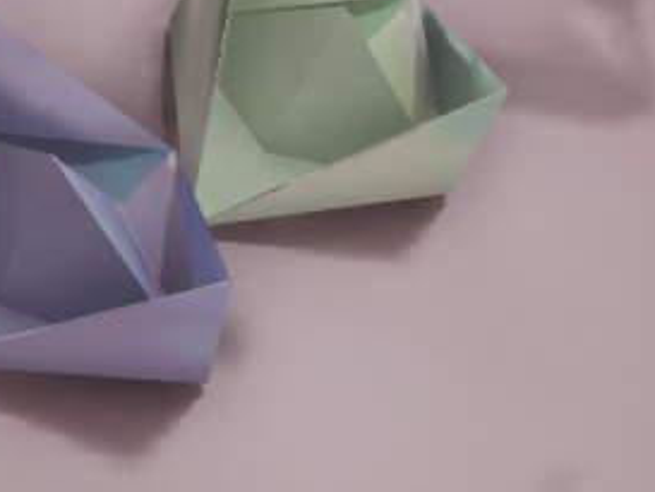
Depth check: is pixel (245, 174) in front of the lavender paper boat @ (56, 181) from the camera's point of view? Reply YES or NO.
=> NO
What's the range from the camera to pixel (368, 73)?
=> 18.4cm
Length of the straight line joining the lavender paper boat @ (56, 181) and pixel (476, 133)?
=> 5.8cm
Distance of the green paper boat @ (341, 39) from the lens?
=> 18.1cm
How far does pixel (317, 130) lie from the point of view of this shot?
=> 19.1cm
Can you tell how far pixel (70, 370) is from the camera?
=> 17.0cm
